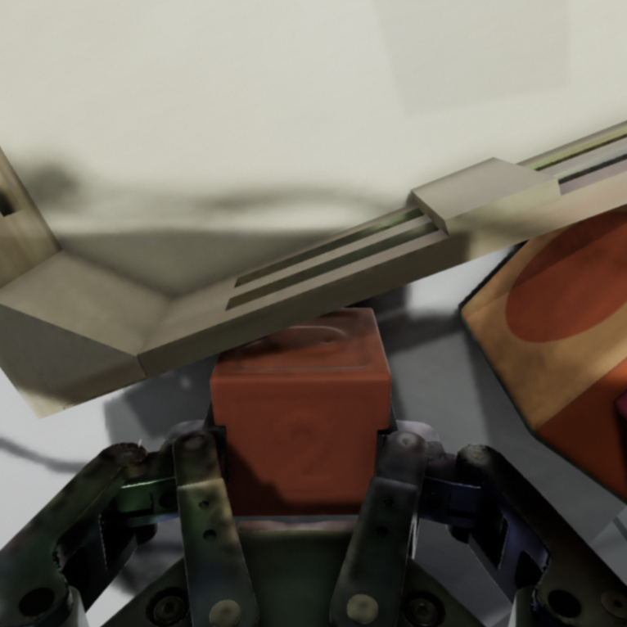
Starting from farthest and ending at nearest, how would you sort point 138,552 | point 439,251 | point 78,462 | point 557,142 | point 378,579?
point 138,552 → point 78,462 → point 557,142 → point 439,251 → point 378,579

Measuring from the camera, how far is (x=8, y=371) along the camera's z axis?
0.488 ft

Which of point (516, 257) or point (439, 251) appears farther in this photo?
point (516, 257)

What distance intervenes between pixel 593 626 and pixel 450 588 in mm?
188

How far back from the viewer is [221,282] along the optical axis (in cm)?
18.4

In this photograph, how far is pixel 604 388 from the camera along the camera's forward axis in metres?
0.121

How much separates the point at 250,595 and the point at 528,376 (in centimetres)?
9.0

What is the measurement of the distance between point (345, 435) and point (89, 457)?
13.3 cm

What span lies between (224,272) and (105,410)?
8.5cm

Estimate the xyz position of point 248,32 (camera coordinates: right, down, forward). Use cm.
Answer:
(-2.0, -8.8, 15.8)

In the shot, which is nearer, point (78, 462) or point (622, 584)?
point (622, 584)

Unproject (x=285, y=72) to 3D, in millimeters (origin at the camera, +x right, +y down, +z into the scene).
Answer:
(-9, -77, 163)

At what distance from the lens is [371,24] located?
0.517ft

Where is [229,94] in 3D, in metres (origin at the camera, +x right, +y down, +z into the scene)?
(-0.027, -0.071, 0.165)

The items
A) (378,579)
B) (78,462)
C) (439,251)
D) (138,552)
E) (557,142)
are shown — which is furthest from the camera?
(138,552)

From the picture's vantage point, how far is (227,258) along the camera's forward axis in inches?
7.34

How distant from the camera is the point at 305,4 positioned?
155 mm

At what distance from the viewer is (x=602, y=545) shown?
93.9 cm

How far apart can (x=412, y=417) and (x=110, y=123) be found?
6.43 inches

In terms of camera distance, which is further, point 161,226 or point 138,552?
point 138,552

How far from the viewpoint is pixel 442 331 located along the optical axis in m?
0.204

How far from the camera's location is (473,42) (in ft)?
0.525

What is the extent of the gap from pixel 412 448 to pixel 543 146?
0.366 ft
